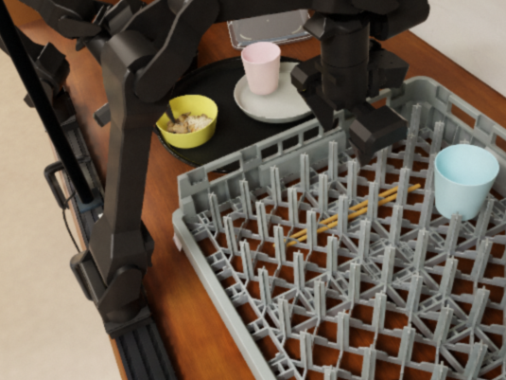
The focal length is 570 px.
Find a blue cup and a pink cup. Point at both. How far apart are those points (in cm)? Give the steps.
Blue cup: at (458, 190), depth ≈ 72.4 cm
Pink cup: at (266, 55), depth ≈ 114.7 cm
Difference in the image plane ≈ 33.1 cm
Depth difference = 114.7 − 72.4 = 42.3 cm
Straight-line distance = √(difference in the image plane² + depth difference²) = √(33.1² + 42.3²) = 53.7 cm
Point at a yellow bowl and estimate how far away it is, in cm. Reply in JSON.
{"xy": [185, 104], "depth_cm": 112.1}
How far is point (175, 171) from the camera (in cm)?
104.1
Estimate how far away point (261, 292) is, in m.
0.78
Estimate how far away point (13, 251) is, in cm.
197.7
